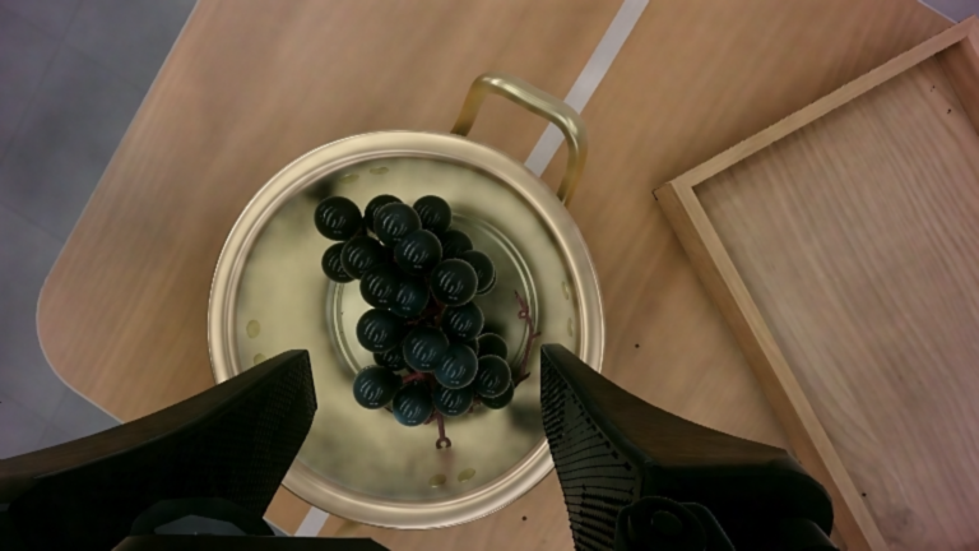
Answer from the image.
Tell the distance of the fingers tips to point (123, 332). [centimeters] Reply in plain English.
I'd put it at 24.2 cm.
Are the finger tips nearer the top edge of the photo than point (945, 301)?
No.
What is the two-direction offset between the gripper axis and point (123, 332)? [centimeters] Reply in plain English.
It's 20.2 cm left and 4.5 cm down in the gripper's frame.
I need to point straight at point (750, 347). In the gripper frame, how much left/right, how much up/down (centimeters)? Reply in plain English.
The alignment correction needed for point (750, 347) in gripper coordinates is 15.8 cm right and 3.6 cm down.
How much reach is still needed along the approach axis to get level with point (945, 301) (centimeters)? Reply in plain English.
About 7.3 cm.
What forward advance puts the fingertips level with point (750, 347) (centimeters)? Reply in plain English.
Around 7.2 cm forward.
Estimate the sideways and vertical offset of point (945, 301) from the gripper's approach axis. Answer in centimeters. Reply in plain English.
Aligning the claw with point (945, 301) in the tool frame takes 25.8 cm right and 1.2 cm down.
